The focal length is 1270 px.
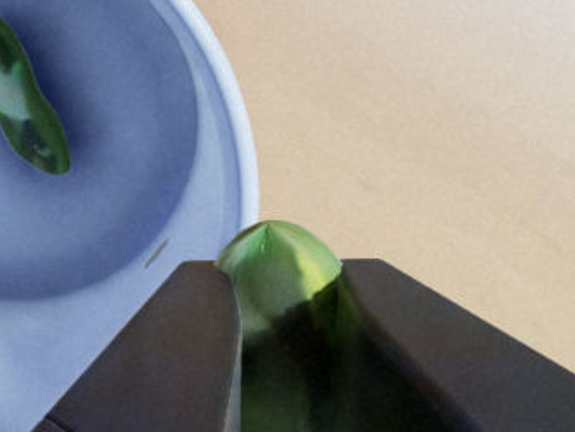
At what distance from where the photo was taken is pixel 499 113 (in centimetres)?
29.6

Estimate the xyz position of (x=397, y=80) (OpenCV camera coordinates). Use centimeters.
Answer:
(2.4, -3.0, 29.3)

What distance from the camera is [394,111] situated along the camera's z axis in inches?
11.57

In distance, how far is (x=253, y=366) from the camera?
106 millimetres

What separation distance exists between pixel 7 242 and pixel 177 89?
52mm

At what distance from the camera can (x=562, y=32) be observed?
0.967ft

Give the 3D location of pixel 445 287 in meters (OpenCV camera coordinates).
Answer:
(0.036, 0.016, 0.302)

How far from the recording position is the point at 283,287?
0.10m

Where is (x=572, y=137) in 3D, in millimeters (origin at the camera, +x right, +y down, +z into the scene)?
(63, -18, 299)

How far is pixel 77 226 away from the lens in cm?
28.3

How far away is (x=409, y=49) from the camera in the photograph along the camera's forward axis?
0.29m

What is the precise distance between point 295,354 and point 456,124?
0.645 feet

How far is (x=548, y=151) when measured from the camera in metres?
0.30

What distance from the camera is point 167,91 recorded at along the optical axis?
28.0cm
